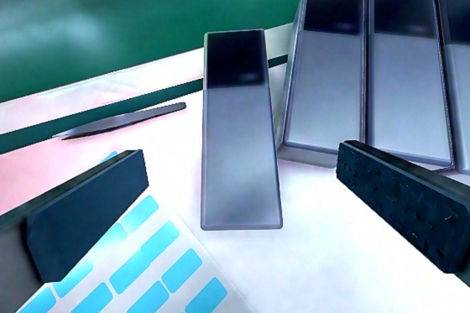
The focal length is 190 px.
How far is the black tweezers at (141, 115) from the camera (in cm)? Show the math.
True size ≈ 11.8 cm
Opposite edges: (64, 135), (186, 105)
Size in pixels = √((186 − 64)² + (135 − 105)²) = 126 px
Depth = focal length × true size / size in pixels = 190 × 11.8 / 126 = 17.8 cm
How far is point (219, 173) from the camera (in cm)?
13.1
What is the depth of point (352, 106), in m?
0.140
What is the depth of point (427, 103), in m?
0.137
